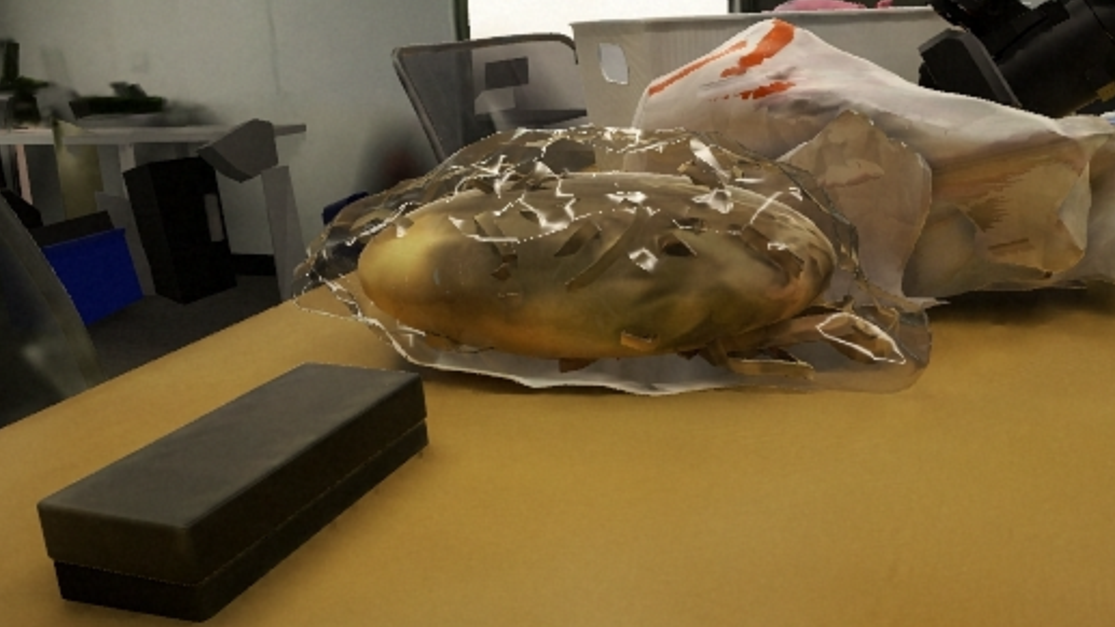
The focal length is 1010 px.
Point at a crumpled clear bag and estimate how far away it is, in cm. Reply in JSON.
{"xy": [600, 283], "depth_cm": 40.3}
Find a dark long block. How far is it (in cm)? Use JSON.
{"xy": [134, 533], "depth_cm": 26.4}
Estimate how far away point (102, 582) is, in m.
0.27
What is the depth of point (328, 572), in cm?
29.0
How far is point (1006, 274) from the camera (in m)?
0.53
